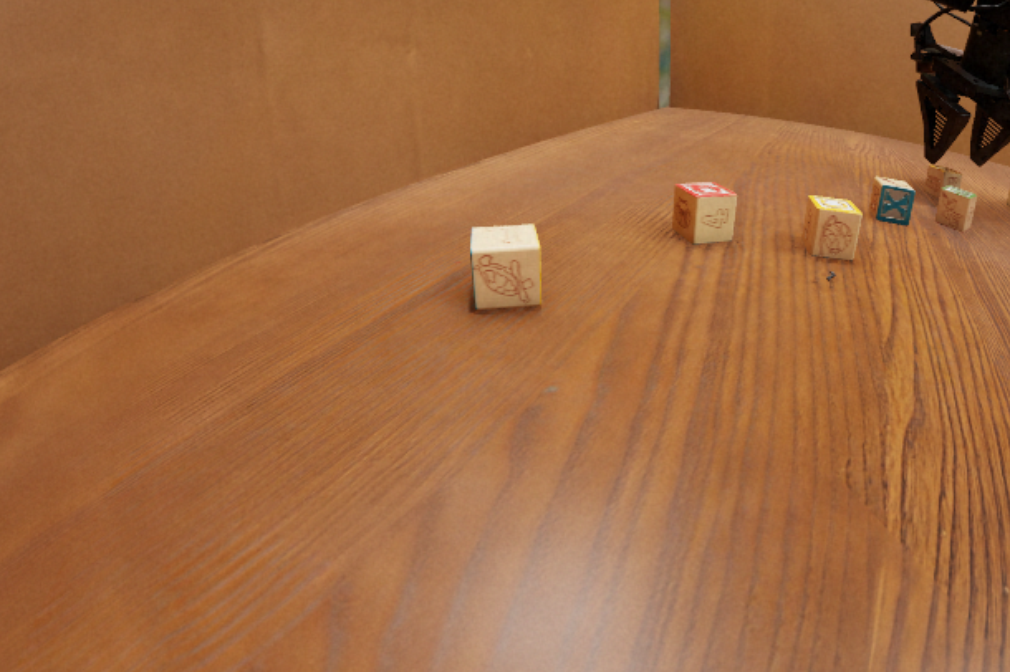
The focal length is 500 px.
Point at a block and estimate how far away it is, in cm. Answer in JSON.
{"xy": [502, 277], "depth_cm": 21.5}
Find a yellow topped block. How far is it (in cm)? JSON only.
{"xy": [836, 239], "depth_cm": 26.0}
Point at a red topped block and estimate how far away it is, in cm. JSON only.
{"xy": [696, 206], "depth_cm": 27.7}
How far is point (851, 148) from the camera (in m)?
0.64
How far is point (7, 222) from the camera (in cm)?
16.8
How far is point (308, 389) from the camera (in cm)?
17.0
